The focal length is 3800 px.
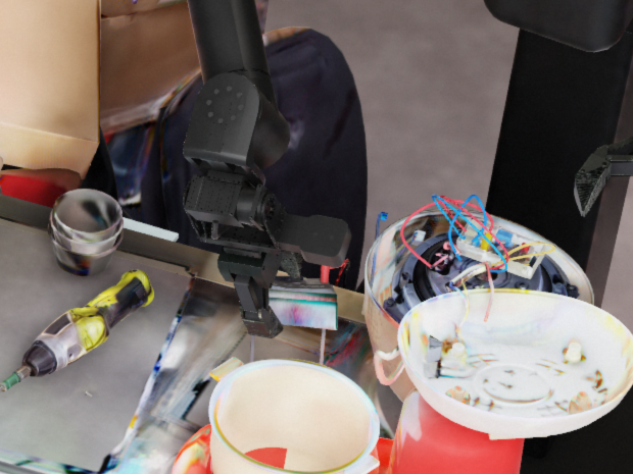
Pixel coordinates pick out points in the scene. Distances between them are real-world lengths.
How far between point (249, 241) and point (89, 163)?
0.624 metres

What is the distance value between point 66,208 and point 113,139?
0.724m

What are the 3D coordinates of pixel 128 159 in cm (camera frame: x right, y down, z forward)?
(-26.7, -11.0, 537.8)

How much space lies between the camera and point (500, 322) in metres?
4.359

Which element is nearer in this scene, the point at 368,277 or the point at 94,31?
the point at 368,277

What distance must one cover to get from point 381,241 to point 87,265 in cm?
36.9

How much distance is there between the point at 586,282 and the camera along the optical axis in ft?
14.615

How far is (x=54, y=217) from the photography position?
458.9cm

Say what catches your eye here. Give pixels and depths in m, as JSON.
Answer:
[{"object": "small round tub", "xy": [95, 206], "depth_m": 4.610}, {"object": "white round container", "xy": [525, 368], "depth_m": 4.306}, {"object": "yellow power drill", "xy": [95, 321], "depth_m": 4.457}, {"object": "cream round container", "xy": [300, 422], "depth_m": 4.396}]

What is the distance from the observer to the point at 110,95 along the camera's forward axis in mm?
5248

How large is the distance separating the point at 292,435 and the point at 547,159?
26.58 inches

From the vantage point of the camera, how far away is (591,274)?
5050 mm

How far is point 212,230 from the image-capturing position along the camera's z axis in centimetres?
417.7

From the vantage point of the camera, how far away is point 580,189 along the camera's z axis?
13.557 ft

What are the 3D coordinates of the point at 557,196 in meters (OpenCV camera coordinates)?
(0.313, -0.053, 4.926)

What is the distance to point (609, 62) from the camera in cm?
477.1

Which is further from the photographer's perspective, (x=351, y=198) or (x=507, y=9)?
(x=351, y=198)

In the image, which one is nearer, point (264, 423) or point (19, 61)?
point (264, 423)
